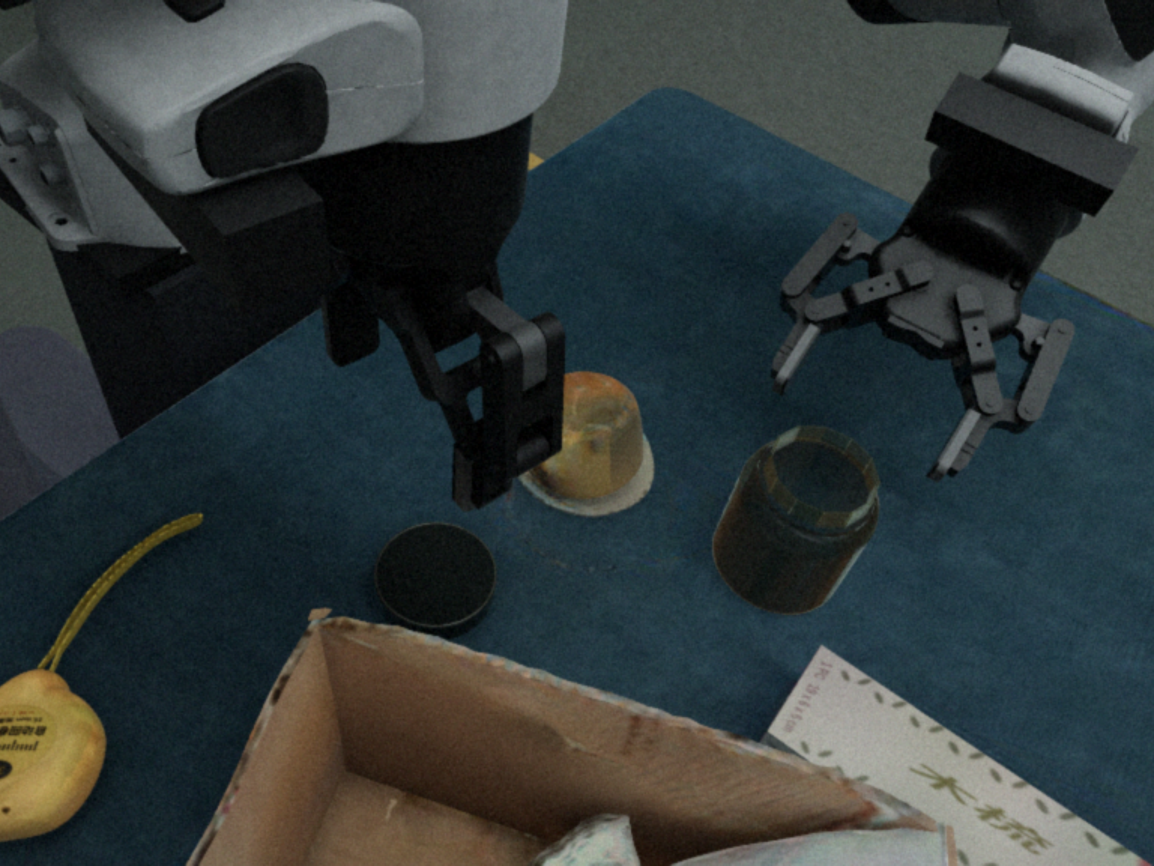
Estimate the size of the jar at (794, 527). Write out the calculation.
Actual size ~ 11.0 cm
Edges: (755, 605), (842, 433)
Apparent size = sqrt((842 - 755)**2 + (605 - 433)**2) = 193 px
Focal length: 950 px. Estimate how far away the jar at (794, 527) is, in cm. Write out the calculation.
Depth = focal length * actual size / apparent size = 950 * 11.0 / 193 = 54.1 cm
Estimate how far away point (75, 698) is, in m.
0.442
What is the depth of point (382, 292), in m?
0.308
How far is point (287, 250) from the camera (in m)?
0.228
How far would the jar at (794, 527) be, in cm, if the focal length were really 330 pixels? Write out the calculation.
Depth = focal length * actual size / apparent size = 330 * 11.0 / 193 = 18.8 cm
